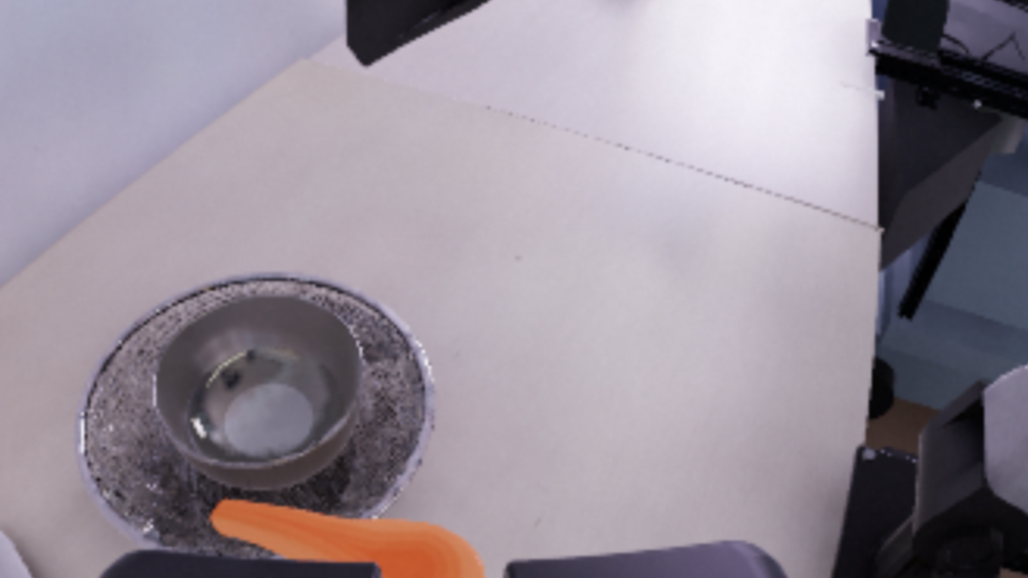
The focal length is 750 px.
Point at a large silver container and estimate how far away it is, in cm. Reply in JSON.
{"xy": [382, 345], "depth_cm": 47.9}
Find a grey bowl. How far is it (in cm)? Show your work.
Location: (276, 379)
Endpoints: (149, 392), (361, 392)
Apparent size = 361 − 149 = 212 px
True size ≈ 13.4 cm
Depth = focal length × true size / apparent size = 750 × 13.4 / 212 = 47.4 cm
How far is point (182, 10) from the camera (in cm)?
70.7
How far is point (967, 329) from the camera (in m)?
1.12
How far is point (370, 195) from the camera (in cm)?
69.5
